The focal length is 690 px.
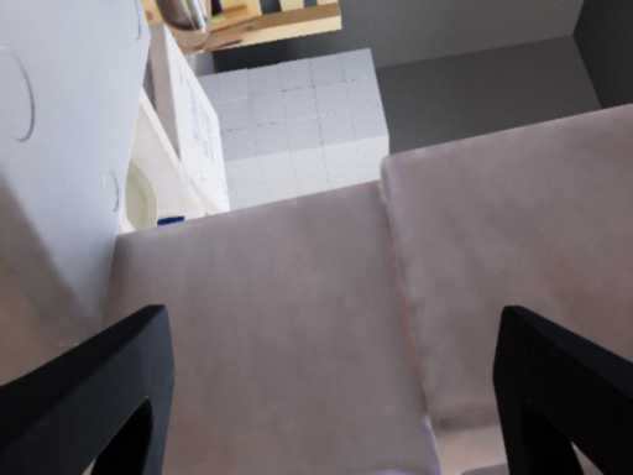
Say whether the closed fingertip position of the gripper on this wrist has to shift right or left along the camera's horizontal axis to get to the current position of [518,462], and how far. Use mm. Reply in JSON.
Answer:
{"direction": "right", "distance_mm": 25}

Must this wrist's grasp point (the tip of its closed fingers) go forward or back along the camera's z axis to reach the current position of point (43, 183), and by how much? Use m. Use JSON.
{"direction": "forward", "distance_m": 0.151}

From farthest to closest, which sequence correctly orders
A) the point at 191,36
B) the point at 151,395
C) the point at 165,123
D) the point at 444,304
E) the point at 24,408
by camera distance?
the point at 191,36 → the point at 165,123 → the point at 444,304 → the point at 151,395 → the point at 24,408

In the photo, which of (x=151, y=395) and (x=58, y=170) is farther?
(x=58, y=170)

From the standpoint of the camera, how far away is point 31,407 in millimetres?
62

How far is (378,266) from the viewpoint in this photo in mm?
320

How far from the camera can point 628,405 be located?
0.064 metres

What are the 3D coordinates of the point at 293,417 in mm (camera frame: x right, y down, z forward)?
(-10, 77, 295)

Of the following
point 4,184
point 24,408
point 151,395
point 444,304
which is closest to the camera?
point 24,408

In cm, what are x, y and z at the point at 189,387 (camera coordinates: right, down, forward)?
(-5.7, 6.7, 30.7)

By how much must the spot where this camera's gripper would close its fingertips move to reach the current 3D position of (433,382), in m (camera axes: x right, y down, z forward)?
(0.045, 0.043, 0.172)

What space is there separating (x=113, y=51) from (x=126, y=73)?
0.078 ft

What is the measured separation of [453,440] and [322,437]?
0.056 meters

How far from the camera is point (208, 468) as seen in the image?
0.290m

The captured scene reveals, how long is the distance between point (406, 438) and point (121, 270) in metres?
0.158

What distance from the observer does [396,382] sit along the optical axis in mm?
296

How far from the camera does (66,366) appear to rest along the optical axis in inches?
2.89

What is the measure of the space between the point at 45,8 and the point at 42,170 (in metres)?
0.071

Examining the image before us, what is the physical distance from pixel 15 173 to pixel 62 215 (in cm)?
4.0

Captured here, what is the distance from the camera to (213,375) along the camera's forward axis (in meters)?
0.308

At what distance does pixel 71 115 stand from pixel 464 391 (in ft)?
0.661

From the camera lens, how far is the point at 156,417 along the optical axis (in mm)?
96

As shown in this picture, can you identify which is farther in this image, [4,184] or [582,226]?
[582,226]

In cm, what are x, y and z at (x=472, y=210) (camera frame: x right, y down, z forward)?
(7.1, -1.2, 31.2)

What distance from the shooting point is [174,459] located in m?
0.294

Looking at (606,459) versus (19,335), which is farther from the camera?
(19,335)

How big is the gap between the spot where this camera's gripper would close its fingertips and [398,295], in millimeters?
209
